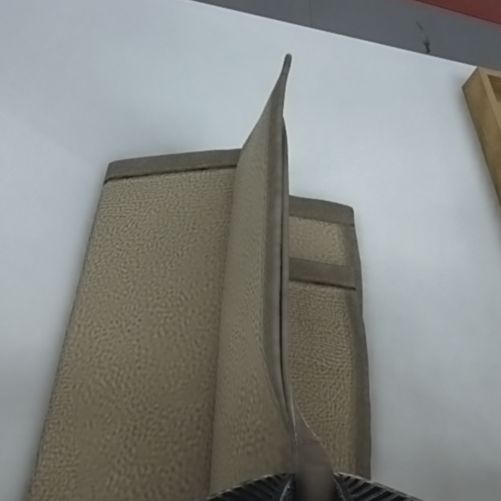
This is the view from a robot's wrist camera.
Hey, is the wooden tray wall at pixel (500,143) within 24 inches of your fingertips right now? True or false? true
